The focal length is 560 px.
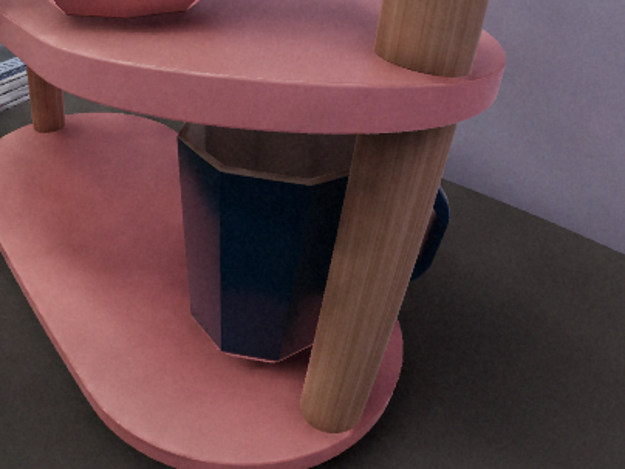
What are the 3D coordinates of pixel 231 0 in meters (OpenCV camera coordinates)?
(-0.030, -0.089, 0.198)

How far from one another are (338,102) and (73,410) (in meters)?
0.220

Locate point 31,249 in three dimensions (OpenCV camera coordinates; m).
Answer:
(-0.176, 0.008, 0.320)

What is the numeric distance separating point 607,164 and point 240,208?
43.1 centimetres

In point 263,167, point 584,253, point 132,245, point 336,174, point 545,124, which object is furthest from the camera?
point 545,124

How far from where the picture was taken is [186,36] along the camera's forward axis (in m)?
0.152

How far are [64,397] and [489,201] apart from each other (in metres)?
0.398

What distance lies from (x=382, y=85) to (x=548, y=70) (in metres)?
0.420

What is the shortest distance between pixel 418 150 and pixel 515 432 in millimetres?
205

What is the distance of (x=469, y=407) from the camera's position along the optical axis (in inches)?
11.90

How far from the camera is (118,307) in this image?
11.49 inches

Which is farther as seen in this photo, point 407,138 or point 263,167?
point 263,167

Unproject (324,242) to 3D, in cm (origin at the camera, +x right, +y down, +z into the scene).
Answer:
(0.5, 0.3, 22.5)

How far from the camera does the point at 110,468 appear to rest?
0.239 metres

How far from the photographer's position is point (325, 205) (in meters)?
0.211

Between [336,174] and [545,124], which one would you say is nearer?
[336,174]

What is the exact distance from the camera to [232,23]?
0.169 meters

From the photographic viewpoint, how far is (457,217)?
0.472 metres

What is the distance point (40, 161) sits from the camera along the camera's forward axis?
40.9 centimetres

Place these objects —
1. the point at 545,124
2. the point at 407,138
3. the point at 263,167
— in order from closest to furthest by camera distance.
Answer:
1. the point at 407,138
2. the point at 263,167
3. the point at 545,124

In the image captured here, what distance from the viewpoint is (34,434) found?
9.64 inches

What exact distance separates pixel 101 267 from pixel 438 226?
0.198 metres
